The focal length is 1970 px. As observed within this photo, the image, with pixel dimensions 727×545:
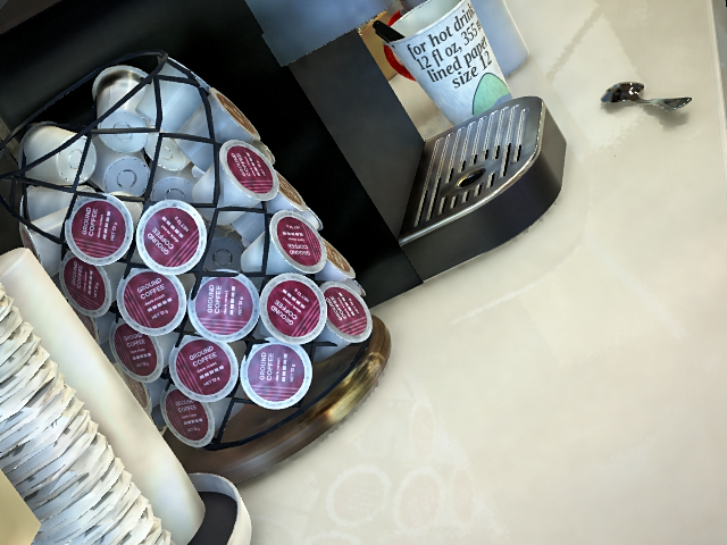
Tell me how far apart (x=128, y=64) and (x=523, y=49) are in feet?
1.700

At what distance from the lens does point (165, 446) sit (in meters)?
1.328

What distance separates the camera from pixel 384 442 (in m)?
1.326

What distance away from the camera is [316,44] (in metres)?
1.455

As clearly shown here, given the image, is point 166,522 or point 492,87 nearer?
point 166,522

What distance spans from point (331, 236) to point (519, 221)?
0.146 meters

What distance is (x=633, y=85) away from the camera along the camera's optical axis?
1.630 metres

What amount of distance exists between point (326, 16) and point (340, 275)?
19.1 cm

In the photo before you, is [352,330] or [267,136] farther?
[267,136]

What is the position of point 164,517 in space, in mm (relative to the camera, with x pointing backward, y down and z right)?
(-1305, 162, -132)

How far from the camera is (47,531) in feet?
3.916

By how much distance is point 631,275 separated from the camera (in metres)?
1.340

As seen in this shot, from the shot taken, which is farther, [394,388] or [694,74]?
[694,74]

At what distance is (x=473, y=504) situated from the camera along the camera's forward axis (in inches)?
46.58

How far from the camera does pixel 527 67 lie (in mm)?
1862

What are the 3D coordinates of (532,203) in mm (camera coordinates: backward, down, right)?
(-1509, -53, 129)

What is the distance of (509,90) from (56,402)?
0.702m
